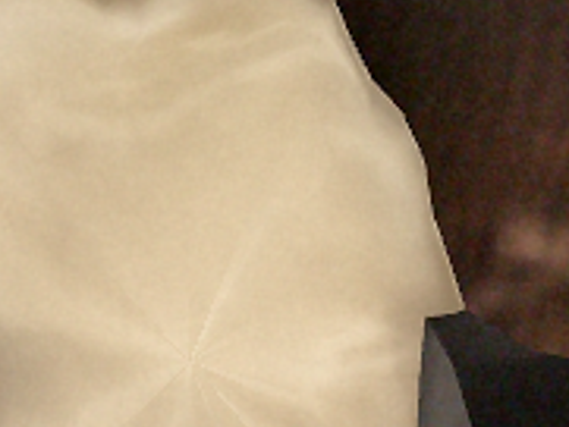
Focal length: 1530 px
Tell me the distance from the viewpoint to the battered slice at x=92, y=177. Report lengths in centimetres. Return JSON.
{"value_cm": 13.1}
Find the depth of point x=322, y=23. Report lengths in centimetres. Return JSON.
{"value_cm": 12.4}
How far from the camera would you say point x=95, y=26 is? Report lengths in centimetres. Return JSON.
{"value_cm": 12.4}
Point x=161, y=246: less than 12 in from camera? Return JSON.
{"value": true}
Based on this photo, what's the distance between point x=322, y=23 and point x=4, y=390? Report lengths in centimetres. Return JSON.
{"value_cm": 4.6}
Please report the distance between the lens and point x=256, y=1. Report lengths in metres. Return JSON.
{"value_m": 0.122}
